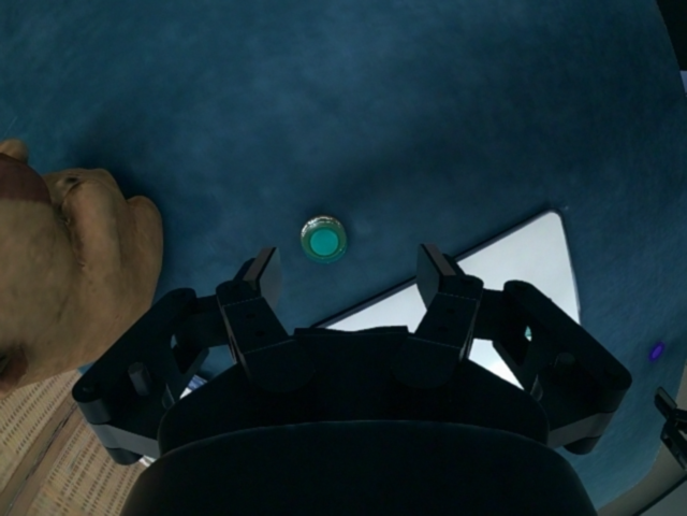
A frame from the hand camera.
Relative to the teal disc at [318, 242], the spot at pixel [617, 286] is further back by 3.6 cm.
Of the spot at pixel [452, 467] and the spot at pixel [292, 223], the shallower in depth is the spot at pixel [452, 467].
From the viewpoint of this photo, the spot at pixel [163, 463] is 3.0 cm away.
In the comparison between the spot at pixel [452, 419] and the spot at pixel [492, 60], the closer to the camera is the spot at pixel [452, 419].
